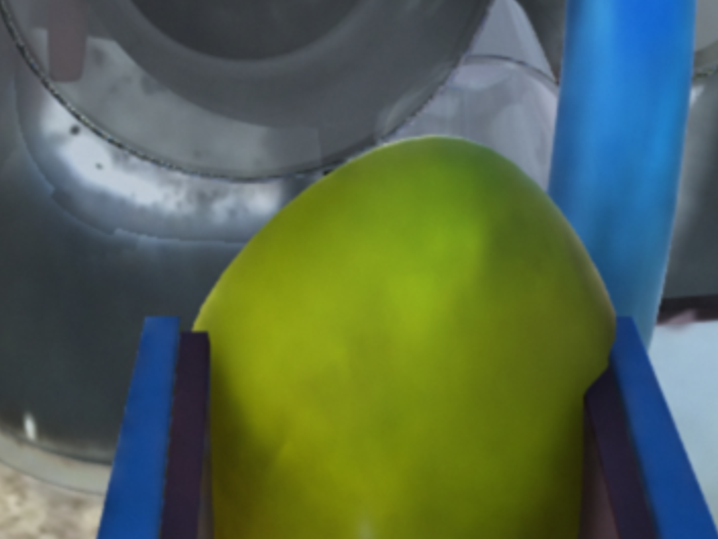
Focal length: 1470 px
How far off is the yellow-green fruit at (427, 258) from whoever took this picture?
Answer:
Its depth is about 125 mm.
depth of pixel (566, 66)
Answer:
Pixel (566, 66) sits about 203 mm away.
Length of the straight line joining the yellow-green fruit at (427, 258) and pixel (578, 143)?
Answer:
About 79 mm apart.
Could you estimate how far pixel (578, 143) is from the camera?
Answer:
199 mm from the camera.
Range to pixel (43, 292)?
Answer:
It's 683 mm away.
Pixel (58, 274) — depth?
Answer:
698 mm or so.
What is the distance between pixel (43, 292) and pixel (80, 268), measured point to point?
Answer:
Close to 32 mm.
